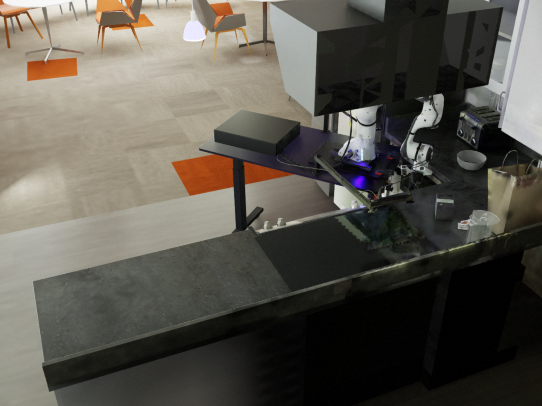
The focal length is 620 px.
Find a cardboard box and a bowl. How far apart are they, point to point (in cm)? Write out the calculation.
Cardboard box: pixel (442, 204), depth ≈ 319.7 cm
Bowl: pixel (466, 154), depth ≈ 375.3 cm
Gap across the image ≈ 42.6 cm
Depth gap = 375.3 - 319.7 = 55.6 cm
Distance = sqrt(gap across the image^2 + depth gap^2) = sqrt(42.6^2 + 55.6^2) = 70.0 cm
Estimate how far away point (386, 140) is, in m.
4.200
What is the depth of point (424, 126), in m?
3.467
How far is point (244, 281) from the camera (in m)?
2.814
